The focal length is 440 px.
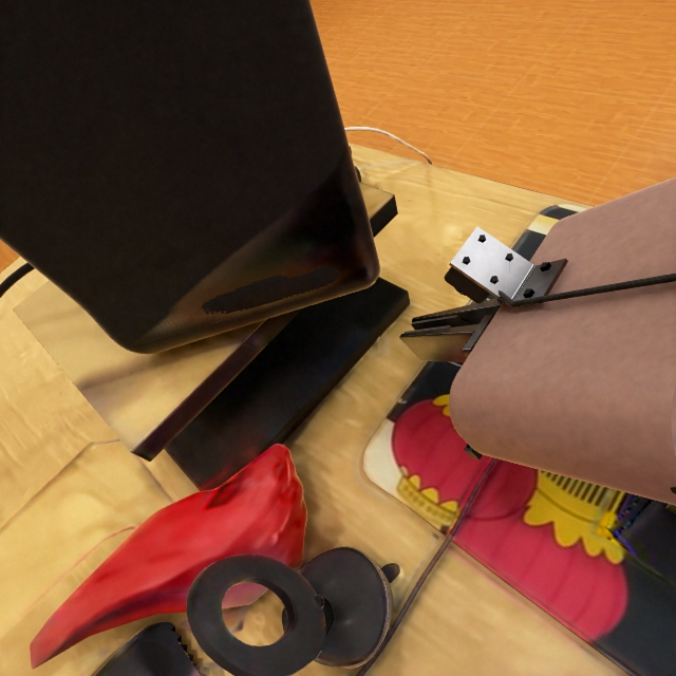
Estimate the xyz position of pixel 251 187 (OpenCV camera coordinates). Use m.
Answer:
(-0.035, -0.060, 0.179)

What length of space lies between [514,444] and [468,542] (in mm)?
132

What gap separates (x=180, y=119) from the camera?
154 millimetres

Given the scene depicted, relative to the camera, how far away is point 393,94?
194.0 cm

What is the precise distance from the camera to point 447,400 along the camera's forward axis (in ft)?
1.080

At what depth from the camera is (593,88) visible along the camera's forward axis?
1621mm

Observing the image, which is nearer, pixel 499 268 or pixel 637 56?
pixel 499 268

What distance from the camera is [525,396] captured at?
0.546 feet

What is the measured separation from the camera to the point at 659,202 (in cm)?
18.9

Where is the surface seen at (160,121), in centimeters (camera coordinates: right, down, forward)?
(-6.1, -7.4, 15.3)

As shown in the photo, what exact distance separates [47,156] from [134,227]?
38 millimetres

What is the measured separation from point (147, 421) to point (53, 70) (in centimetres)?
17.0

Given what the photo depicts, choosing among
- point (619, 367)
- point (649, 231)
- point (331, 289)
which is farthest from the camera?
point (331, 289)

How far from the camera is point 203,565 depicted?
27.8cm

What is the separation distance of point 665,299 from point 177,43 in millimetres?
176

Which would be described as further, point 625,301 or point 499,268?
point 499,268

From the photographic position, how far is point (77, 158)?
158 mm
